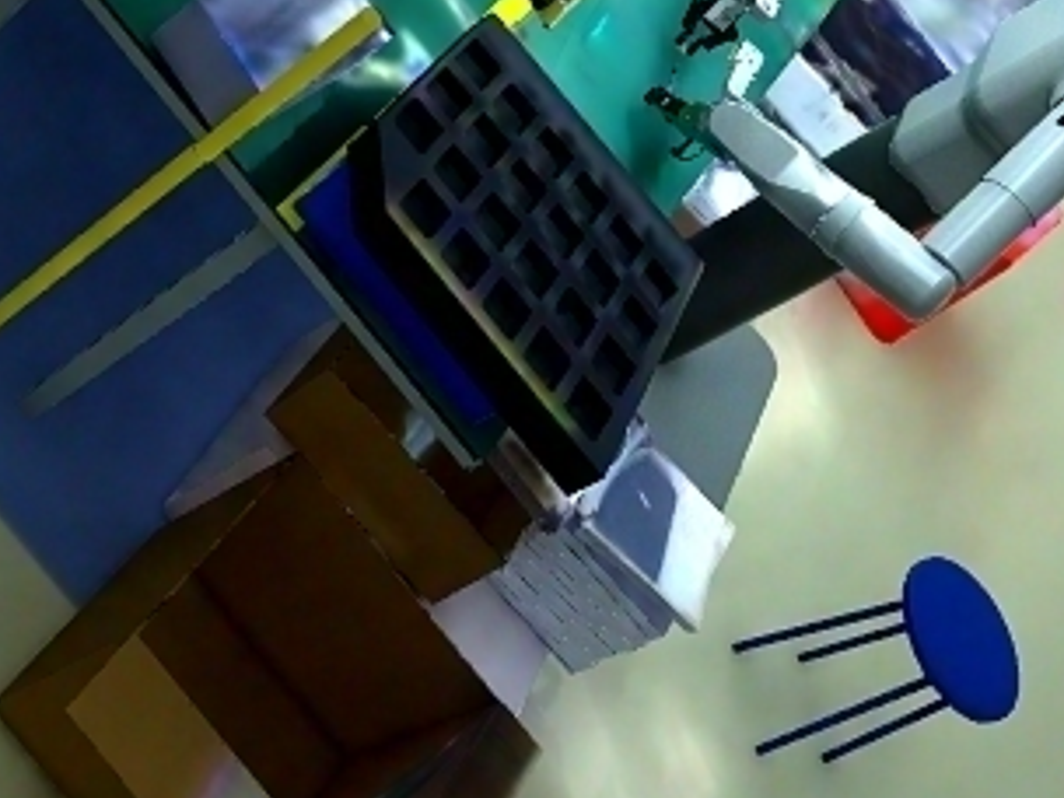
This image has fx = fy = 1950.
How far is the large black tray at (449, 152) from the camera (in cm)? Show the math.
True size ≈ 45.9 cm
Edge pixels: (399, 95), (644, 391)
Size in pixels = sqrt((644 - 399)^2 + (391 - 95)^2) = 384 px
Distance = focal length * true size / size in pixels = 1950 * 45.9 / 384 = 233.1 cm
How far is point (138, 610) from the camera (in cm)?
237.5
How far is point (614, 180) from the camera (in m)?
2.50
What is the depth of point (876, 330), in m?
4.27
